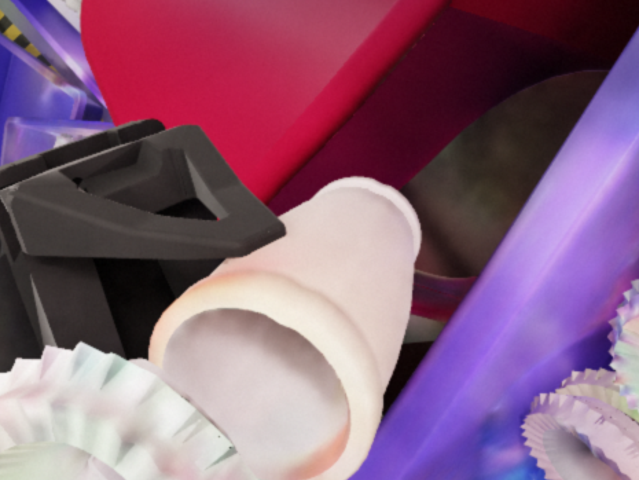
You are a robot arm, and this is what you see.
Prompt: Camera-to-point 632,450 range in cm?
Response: approx. 26.6 cm

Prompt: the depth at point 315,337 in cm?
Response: approx. 12.9 cm

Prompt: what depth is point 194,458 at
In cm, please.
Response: approx. 8.8 cm

